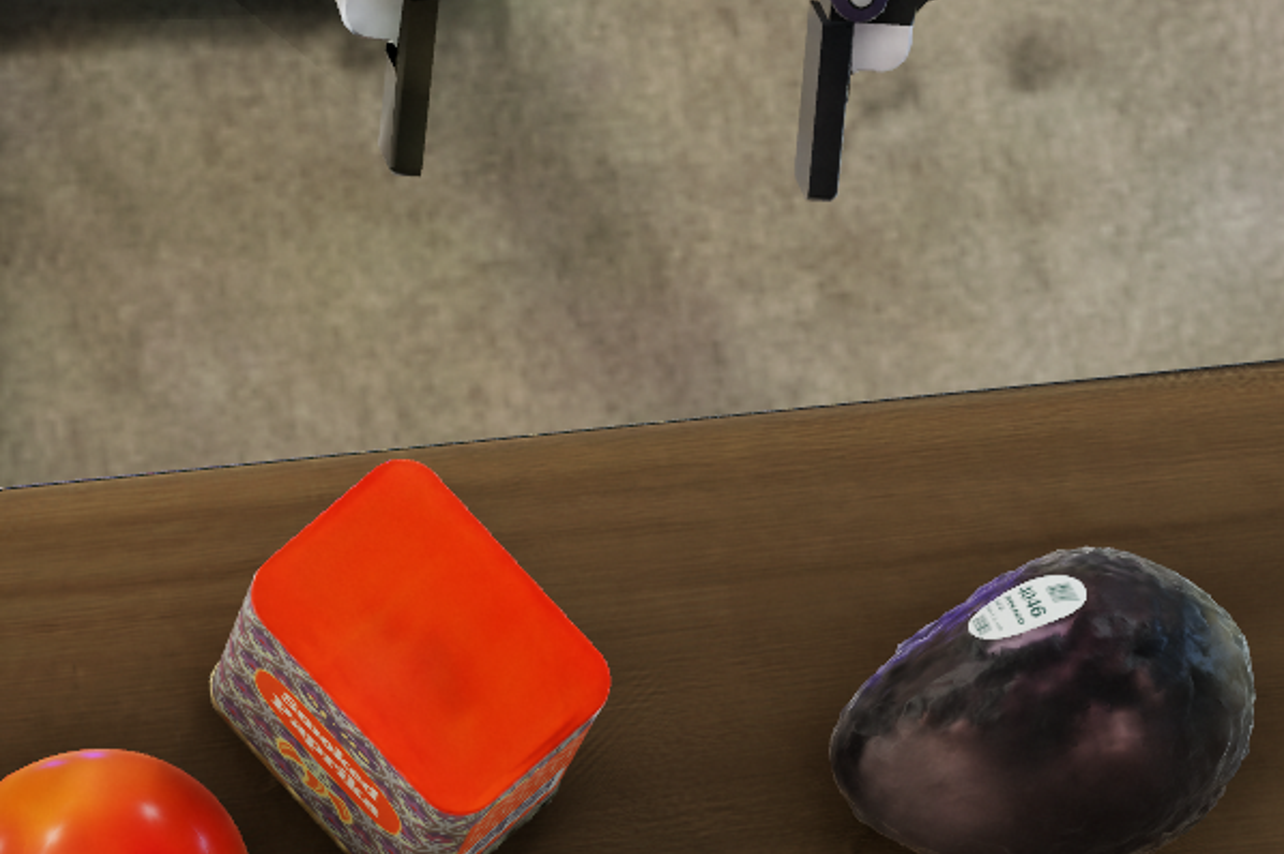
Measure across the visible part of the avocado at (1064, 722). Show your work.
True span ≈ 7.8 cm
Edge pixels: (897, 840), (1225, 610)
Apparent span = √((1225 - 897)² + (840 - 610)²) = 401 px
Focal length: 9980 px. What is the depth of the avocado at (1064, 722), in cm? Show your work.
Depth = focal length × true span / apparent span = 9980 × 7.8 / 401 = 194.1 cm
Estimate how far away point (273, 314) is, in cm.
344.4
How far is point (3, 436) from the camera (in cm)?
341.5
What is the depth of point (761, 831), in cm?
198.2
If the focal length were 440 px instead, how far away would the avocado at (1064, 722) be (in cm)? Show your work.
Depth = focal length × true span / apparent span = 440 × 7.8 / 401 = 8.6 cm
